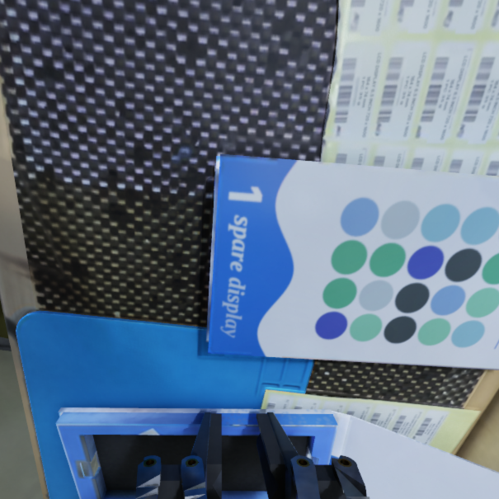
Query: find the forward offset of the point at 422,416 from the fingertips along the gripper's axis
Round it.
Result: Close to 3cm.
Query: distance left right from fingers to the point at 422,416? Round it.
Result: It's 15cm to the right.
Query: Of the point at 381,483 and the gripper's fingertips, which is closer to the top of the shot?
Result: The gripper's fingertips are nearer the top of the shot than the point at 381,483.
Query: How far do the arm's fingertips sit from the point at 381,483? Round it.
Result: Roughly 12cm.
